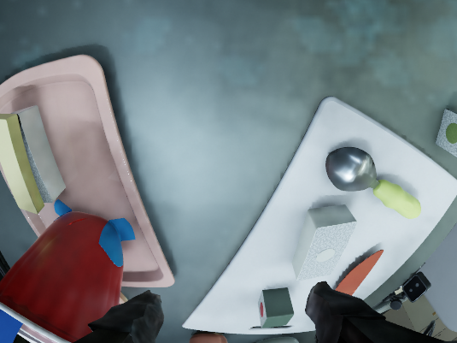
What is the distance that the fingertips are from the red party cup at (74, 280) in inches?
3.8
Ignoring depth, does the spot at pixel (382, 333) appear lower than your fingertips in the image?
yes
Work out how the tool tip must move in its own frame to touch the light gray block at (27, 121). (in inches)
5.4 left, 3.0 up, 1.6 forward
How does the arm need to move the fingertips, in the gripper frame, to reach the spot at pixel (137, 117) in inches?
2.3 left, 3.0 up, 2.4 forward
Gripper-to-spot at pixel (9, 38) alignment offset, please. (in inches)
6.6 left, 5.6 up
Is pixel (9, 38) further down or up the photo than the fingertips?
up
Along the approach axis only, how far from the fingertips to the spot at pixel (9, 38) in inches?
1.4
